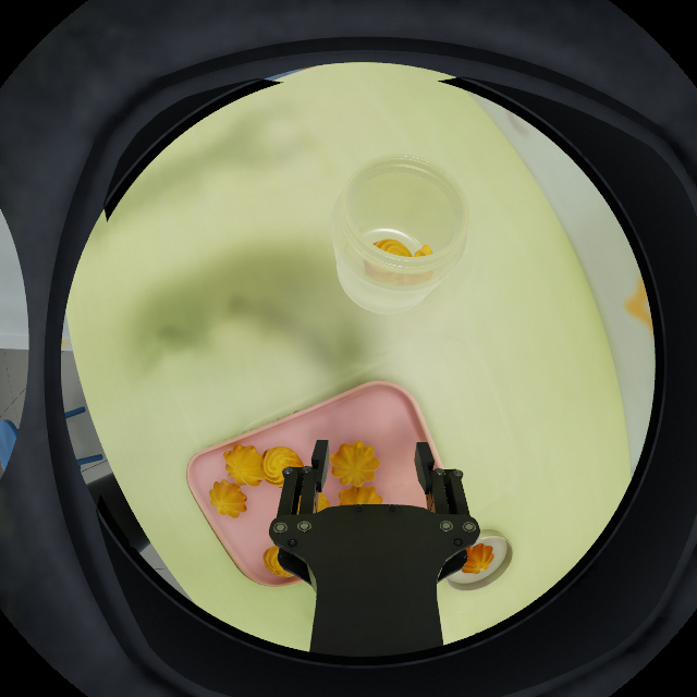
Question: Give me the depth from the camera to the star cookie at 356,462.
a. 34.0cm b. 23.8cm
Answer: b

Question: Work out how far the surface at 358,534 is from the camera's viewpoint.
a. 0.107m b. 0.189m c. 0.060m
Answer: a

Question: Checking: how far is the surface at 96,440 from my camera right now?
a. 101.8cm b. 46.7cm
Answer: a

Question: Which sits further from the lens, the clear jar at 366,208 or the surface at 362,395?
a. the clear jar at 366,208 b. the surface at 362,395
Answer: b

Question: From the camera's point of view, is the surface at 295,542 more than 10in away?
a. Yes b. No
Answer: b

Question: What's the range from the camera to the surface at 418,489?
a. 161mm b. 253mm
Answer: b

